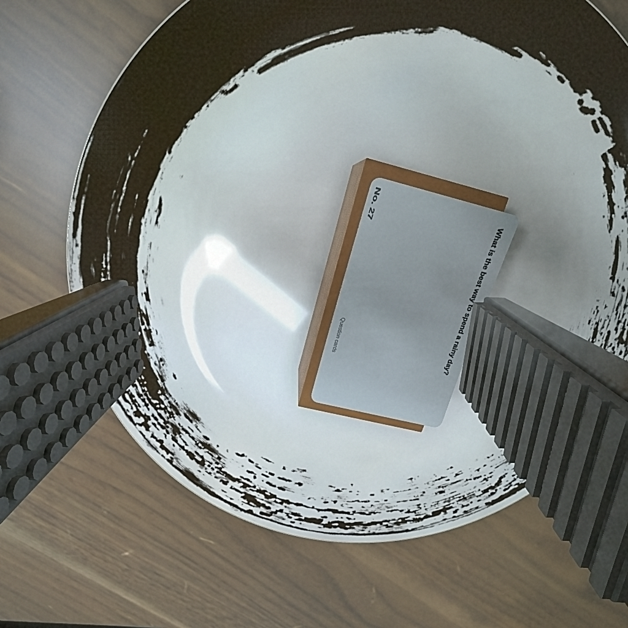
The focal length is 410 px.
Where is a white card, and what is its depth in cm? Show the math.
Pixel: (375, 333)
Opposite edges: (383, 416), (446, 196)
Apparent size = √((446 − 383)² + (416 − 196)²) = 229 px
Real size ≈ 8.6 cm
Distance from the camera = focal length × real size / apparent size = 410 × 8.6 / 229 = 15.4 cm
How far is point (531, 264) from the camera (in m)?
0.191
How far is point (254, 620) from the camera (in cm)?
25.1
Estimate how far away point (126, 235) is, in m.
0.174
